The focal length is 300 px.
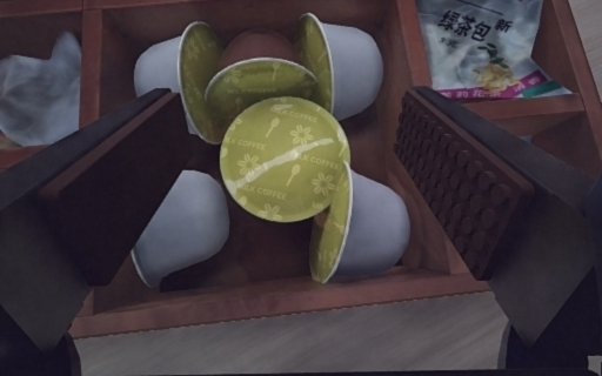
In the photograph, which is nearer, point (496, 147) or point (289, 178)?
point (496, 147)

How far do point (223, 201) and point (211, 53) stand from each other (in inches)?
2.65

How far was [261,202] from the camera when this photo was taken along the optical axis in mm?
118

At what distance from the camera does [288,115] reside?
0.124 metres

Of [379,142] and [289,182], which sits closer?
[289,182]

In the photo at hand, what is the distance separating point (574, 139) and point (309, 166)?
0.350 ft

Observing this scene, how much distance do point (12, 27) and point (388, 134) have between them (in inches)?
6.78

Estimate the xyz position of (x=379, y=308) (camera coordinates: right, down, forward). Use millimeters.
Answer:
(39, 59, 146)

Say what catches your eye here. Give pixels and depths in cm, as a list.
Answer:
- green topped coffee capsule (308, 147): 12.1 cm

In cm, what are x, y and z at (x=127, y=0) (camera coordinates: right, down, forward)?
(-7.1, -7.7, 12.1)

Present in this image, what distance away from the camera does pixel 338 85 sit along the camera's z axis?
123 millimetres

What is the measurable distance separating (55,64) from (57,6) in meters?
0.023

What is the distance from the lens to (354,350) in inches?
5.60

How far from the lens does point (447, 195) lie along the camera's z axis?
6.1 centimetres

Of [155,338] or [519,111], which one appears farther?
[155,338]

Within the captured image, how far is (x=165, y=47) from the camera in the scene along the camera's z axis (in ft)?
0.407

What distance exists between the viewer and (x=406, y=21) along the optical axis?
12.0cm

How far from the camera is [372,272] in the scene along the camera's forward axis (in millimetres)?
119
